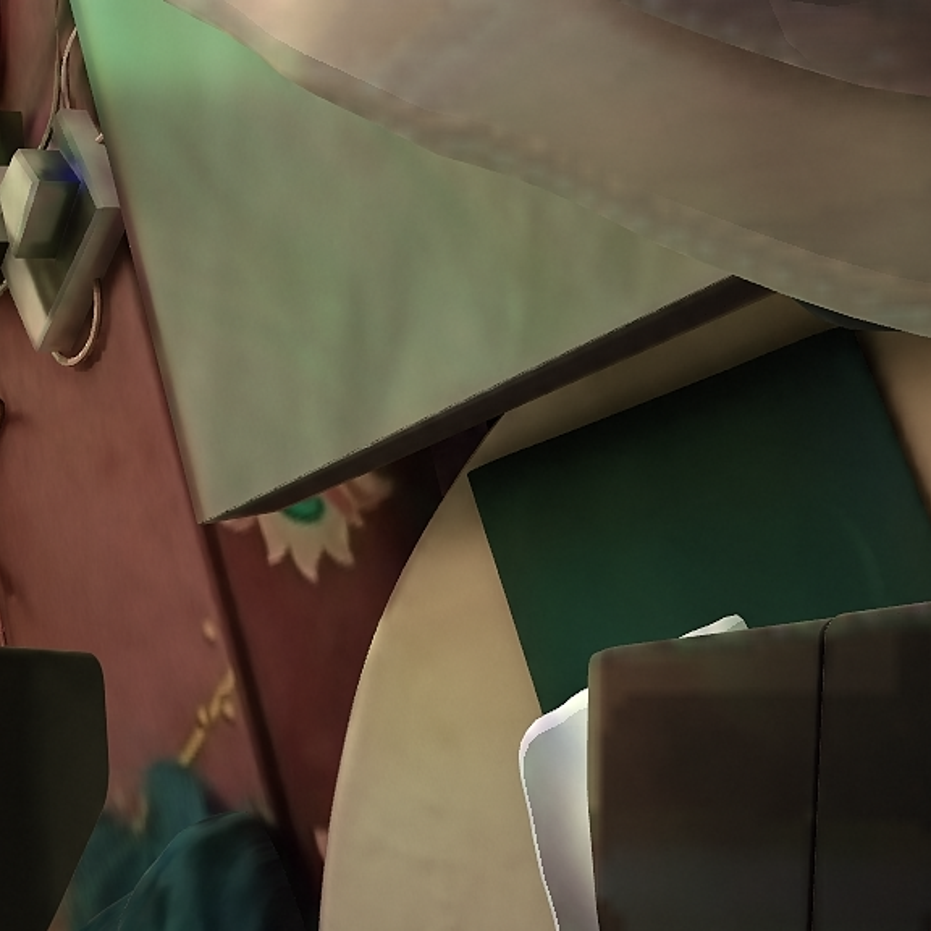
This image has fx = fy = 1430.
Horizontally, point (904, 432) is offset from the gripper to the right.
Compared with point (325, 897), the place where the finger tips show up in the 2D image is higher.
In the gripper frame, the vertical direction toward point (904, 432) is down.
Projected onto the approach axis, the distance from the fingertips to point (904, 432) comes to 34.1cm.
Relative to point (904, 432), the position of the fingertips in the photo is lower.
